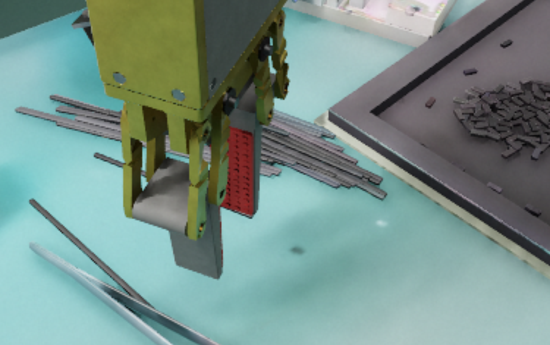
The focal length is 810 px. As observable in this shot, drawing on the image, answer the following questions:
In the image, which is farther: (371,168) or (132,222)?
(371,168)

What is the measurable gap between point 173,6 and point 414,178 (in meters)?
0.27

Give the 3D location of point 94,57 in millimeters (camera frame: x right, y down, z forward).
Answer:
(-125, -79, 559)

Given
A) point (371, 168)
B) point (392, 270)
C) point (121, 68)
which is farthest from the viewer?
point (371, 168)

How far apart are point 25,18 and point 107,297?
1635 millimetres

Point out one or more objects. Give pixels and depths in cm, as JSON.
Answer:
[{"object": "small dark grey tray", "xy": [539, 24], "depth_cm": 59.7}, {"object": "metal tweezers", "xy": [118, 297], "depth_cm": 41.2}]

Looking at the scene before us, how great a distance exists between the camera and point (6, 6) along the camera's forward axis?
1.93 m

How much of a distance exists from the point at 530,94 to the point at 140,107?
0.33 m

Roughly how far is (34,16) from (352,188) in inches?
62.97

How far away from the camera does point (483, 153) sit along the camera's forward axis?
500mm

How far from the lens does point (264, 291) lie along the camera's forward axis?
1.401 ft

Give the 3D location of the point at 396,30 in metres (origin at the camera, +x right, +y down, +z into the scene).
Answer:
(0.086, -0.100, 0.577)

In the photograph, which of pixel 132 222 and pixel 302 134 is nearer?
pixel 132 222

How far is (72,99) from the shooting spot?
525 mm

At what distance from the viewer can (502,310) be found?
42.5cm

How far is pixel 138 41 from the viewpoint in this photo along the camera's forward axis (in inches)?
10.46

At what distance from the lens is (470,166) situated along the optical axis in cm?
49.1

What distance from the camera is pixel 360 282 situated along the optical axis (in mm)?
434
